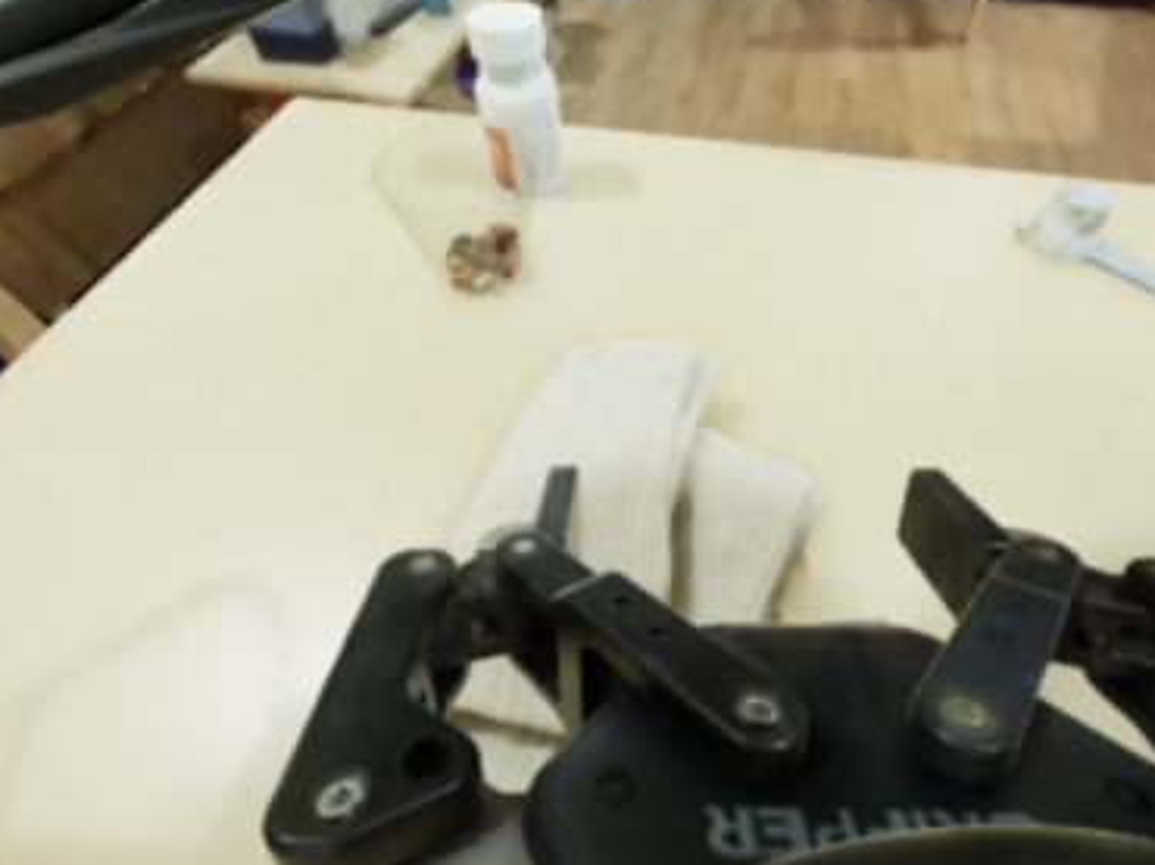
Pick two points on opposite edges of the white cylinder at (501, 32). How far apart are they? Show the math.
True size ~ 4.3 cm
Opposite edges: (469, 32), (545, 32)
Size in pixels = 545 - 469 = 76 px
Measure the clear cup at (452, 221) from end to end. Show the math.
True size ~ 9.6 cm
Opposite edges: (452, 119), (452, 293)
Size in pixels = 293 - 119 = 174 px
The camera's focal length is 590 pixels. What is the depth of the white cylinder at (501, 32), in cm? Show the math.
Depth = focal length * true size / size in pixels = 590 * 4.3 / 76 = 33.4 cm
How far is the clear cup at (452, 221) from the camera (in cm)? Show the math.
Depth = focal length * true size / size in pixels = 590 * 9.6 / 174 = 32.6 cm
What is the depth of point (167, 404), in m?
0.31
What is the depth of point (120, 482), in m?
0.29
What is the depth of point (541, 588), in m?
0.10
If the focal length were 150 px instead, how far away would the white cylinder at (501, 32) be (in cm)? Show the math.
Depth = focal length * true size / size in pixels = 150 * 4.3 / 76 = 8.5 cm
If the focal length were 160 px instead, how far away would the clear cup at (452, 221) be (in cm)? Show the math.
Depth = focal length * true size / size in pixels = 160 * 9.6 / 174 = 8.8 cm
